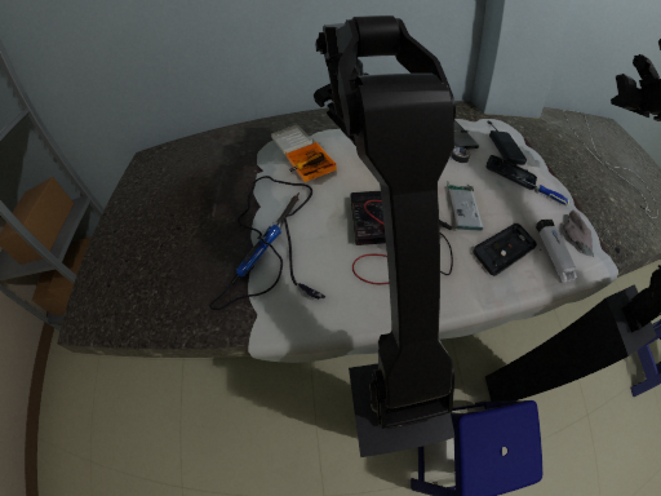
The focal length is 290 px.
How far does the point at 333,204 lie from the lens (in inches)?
24.01

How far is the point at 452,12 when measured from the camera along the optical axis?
2.004 feet

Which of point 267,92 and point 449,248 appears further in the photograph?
point 267,92

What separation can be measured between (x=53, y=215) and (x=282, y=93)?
105.4 centimetres

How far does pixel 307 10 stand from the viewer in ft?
2.00

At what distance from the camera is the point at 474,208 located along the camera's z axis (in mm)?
557

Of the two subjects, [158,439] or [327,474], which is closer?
[327,474]

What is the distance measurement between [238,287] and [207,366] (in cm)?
87.6

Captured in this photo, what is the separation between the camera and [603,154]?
68.3 centimetres

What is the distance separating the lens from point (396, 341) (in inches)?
10.14

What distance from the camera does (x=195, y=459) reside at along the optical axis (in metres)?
0.89

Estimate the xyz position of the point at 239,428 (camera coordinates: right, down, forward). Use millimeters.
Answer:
(-372, 737, 983)

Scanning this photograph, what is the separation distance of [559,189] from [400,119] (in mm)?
701

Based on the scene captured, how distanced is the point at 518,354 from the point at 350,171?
1092 millimetres

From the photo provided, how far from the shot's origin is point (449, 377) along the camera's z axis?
25.3 cm

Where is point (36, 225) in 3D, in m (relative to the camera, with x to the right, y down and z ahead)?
(-1.141, -0.088, 0.703)

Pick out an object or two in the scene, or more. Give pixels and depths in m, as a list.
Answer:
- black casing cover [533, 178]: 0.614 m
- black plastic casing [493, 262]: 0.487 m
- soldering iron [256, 252]: 0.527 m
- blue stool [470, 456]: 0.513 m
- plastic container [288, 146]: 0.755 m

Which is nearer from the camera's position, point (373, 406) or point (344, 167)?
point (373, 406)
